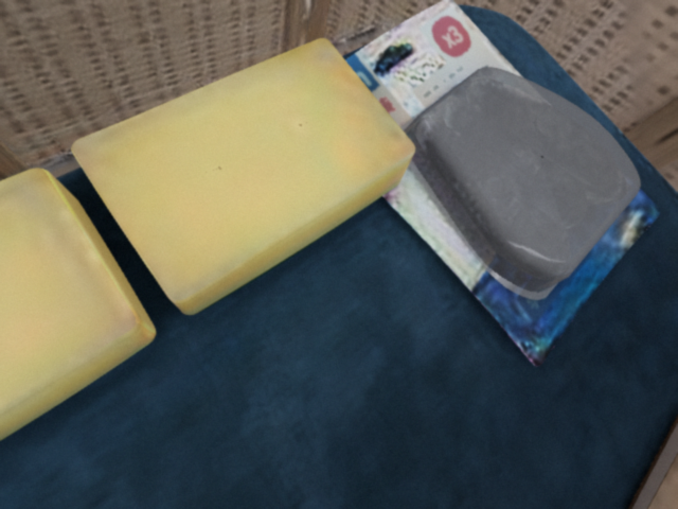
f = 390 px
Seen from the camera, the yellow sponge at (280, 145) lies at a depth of 144 mm.
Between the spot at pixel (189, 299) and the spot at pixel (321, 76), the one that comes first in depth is the spot at pixel (189, 299).
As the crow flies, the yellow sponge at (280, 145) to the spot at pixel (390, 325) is 86 mm.
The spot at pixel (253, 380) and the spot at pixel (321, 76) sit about 122 mm from each other.
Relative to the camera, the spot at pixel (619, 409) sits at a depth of 179 mm.
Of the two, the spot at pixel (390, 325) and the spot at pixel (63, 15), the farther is the spot at pixel (63, 15).
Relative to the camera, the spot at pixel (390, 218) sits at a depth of 186 mm.
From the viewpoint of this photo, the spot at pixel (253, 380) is 152 mm away.
